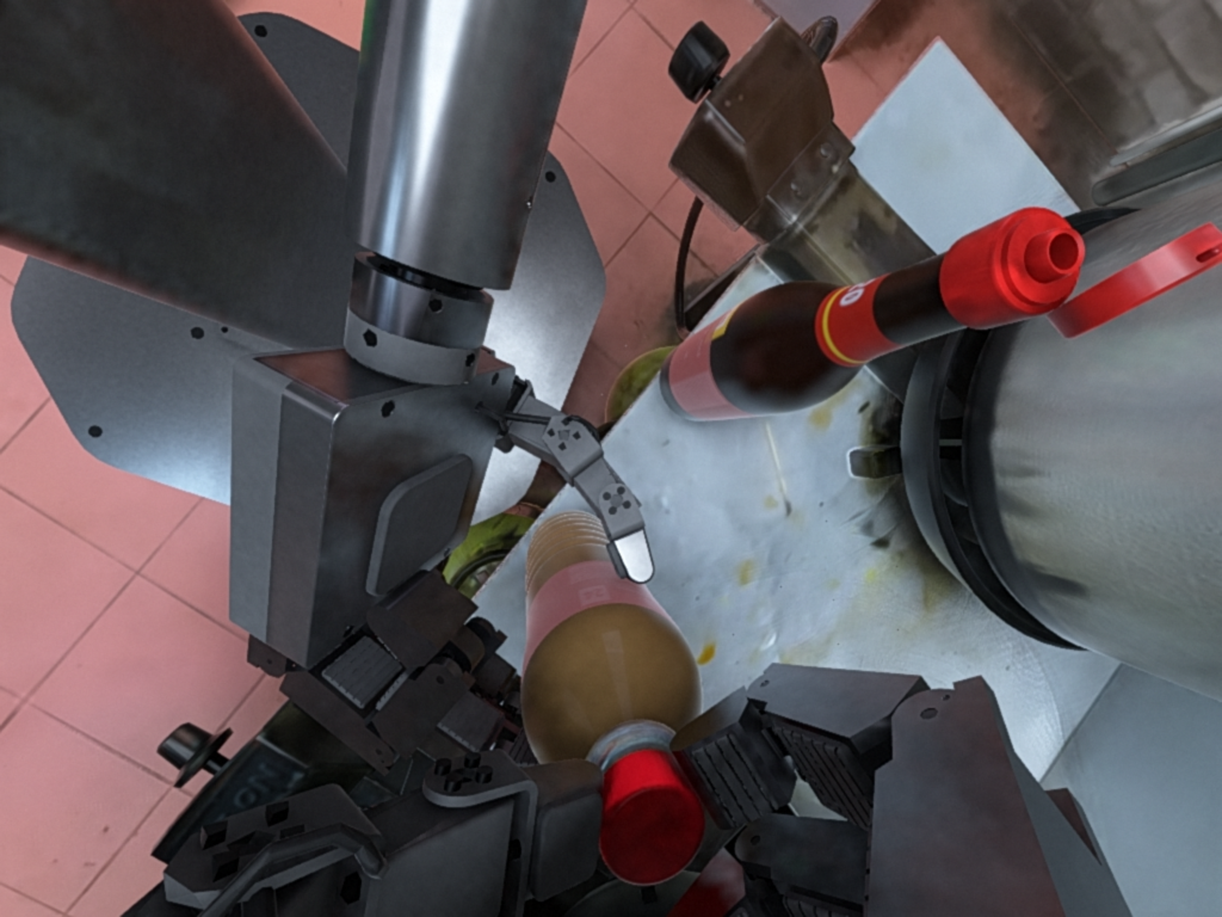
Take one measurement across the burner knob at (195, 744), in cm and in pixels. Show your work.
Real span ≈ 3.7 cm
Opposite edges: (185, 722), (210, 773)
Apparent span = √((210 − 185)² + (773 − 722)²) = 57 px
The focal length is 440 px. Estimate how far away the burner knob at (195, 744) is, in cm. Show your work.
Distance from the camera = focal length × real span ÷ apparent span = 440 × 3.7 ÷ 57 = 28.6 cm
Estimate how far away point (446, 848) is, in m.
0.089
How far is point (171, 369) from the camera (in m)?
0.464
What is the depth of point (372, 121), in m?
0.106
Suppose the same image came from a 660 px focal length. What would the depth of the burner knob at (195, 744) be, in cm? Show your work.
Distance from the camera = focal length × real span ÷ apparent span = 660 × 3.7 ÷ 57 = 42.8 cm
